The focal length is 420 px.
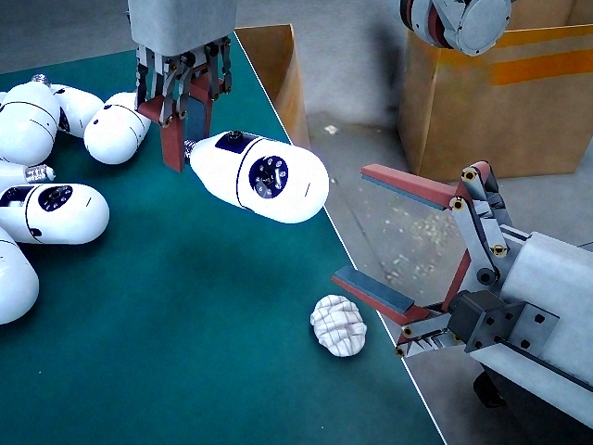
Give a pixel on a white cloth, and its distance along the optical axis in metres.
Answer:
(345, 339), 0.345 metres

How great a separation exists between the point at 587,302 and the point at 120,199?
19.04 inches

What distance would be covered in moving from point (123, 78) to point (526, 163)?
133.7cm

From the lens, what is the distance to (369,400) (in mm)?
329

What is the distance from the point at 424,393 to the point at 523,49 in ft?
3.197

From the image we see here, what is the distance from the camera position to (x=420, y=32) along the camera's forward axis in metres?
0.466

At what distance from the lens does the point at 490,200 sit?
262mm

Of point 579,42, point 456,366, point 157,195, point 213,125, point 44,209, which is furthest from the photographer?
point 579,42

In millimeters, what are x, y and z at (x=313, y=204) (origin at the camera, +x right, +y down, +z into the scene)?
(14, -15, 341)

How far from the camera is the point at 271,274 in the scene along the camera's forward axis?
0.424 meters

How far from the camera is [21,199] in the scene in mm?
434

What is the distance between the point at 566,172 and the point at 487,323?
1.588m

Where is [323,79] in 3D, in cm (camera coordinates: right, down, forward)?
(14.0, -73.5, 216.4)

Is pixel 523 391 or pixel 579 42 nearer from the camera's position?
pixel 523 391

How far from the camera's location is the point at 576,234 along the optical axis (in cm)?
132.5

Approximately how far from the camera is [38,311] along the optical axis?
0.412 m

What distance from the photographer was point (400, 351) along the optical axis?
0.297m

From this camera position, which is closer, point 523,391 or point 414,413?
point 414,413
